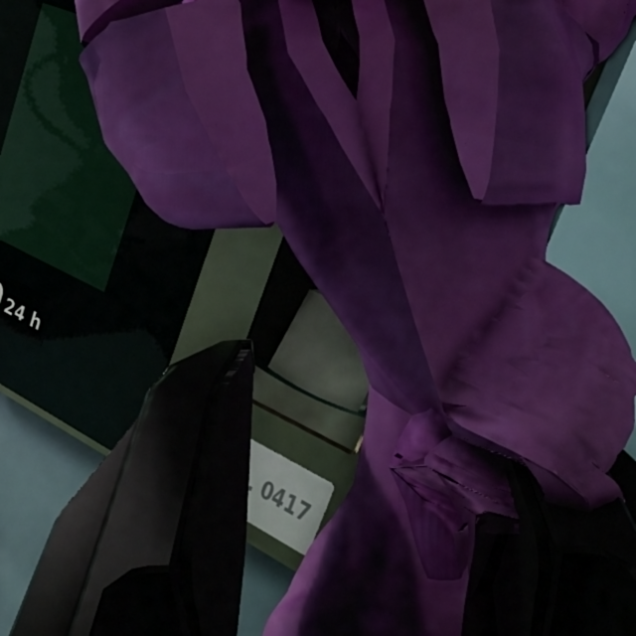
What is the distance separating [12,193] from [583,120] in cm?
14.4

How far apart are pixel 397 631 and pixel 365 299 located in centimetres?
3.5

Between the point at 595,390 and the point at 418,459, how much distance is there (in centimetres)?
1.9

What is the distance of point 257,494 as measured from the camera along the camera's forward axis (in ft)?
0.479

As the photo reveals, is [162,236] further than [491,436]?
Yes

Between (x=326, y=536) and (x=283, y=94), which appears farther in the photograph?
(x=326, y=536)

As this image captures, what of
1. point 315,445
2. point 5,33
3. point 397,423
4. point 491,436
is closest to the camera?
point 491,436

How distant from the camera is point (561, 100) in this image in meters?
0.061

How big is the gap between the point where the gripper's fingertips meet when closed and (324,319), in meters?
0.042

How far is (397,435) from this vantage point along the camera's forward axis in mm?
87

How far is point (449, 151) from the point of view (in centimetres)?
6.4

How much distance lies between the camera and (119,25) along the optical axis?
63mm

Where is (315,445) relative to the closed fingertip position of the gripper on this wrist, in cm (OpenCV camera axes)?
(-0.6, 2.0, 3.1)

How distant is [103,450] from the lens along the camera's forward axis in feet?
0.531

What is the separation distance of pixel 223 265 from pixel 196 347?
1.9 cm

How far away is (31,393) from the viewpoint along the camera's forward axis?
0.170 meters

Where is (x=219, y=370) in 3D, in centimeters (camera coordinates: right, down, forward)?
(-1.2, 0.6, 8.6)

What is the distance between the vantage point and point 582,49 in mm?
75

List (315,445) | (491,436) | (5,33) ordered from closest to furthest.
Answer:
(491,436)
(315,445)
(5,33)

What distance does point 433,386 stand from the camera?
0.064 metres

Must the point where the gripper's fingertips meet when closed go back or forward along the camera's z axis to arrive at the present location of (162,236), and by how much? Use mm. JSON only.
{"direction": "forward", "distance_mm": 44}

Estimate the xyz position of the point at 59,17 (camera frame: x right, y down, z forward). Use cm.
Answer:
(-6.0, -7.0, 16.3)

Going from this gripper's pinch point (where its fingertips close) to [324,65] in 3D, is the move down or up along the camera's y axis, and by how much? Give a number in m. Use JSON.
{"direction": "up", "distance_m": 0.028}

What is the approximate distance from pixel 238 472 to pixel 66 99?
0.370 ft

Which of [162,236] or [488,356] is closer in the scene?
[488,356]

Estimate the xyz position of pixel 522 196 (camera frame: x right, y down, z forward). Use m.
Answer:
(0.018, -0.010, 0.060)
